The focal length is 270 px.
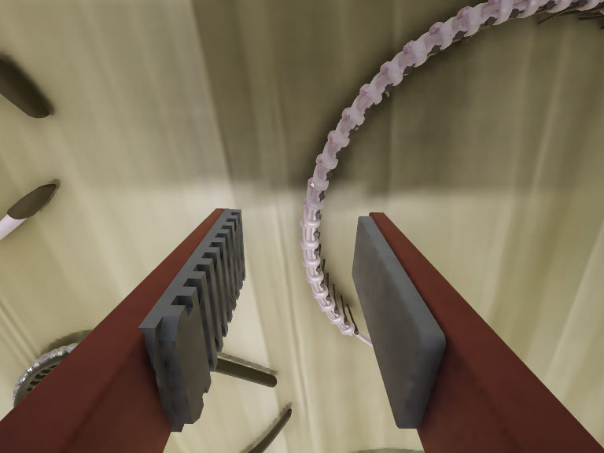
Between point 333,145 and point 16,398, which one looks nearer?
point 333,145

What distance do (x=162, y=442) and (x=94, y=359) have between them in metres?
0.018

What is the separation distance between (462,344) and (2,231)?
149mm

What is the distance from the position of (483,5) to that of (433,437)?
0.301ft

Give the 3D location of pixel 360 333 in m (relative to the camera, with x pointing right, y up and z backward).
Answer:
(0.024, -0.044, -0.113)

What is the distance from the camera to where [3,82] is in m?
0.082

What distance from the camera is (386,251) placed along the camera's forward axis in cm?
5.2

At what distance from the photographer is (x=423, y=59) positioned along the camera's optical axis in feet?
0.233

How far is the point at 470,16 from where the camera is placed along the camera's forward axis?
6.7cm

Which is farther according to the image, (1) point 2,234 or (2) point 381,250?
(1) point 2,234

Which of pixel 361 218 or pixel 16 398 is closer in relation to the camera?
pixel 361 218

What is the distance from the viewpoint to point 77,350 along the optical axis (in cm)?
2.9

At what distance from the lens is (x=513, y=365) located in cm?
2.9

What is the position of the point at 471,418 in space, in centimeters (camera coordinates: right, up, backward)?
(1.7, -2.0, -2.8)

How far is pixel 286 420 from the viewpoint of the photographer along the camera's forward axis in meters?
0.145

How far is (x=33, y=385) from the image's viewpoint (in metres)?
0.135
